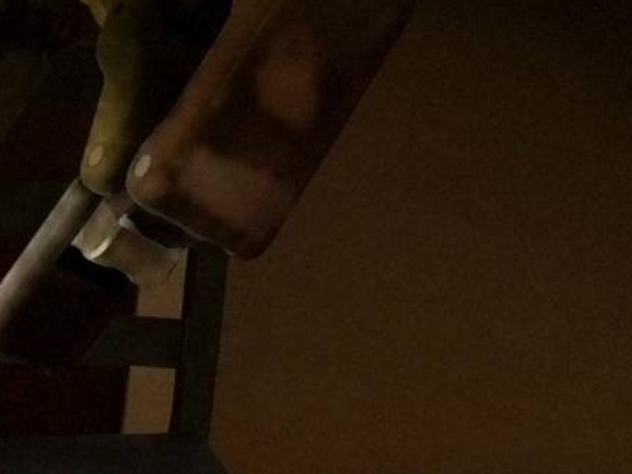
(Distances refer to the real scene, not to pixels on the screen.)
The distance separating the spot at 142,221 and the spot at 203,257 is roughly 1.25m.
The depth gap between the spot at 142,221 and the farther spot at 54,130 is 1.62m.
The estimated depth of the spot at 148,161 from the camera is 0.30m.
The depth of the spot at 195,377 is 1.60m.
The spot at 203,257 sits 1.56m from the camera.
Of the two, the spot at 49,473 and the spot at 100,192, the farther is the spot at 49,473.
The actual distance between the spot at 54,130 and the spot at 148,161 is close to 1.65m.
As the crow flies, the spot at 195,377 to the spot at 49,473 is 0.16m.
